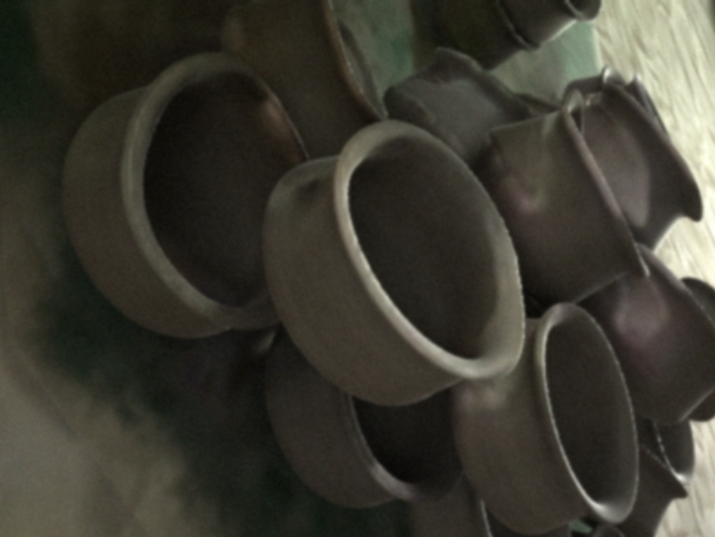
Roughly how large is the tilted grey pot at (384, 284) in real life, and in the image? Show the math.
Real size: about 16.8 cm
Opposite edges: (348, 140), (432, 393)
Apparent size = sqrt((432 - 348)^2 + (393 - 140)^2) = 267 px
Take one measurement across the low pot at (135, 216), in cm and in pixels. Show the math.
Real size: about 18.9 cm
Opposite edges: (158, 332), (204, 52)
Apparent size = sqrt((204 - 158)^2 + (332 - 52)^2) = 284 px
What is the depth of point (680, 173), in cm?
71.8
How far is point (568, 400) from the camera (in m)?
0.67
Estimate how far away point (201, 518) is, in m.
0.52
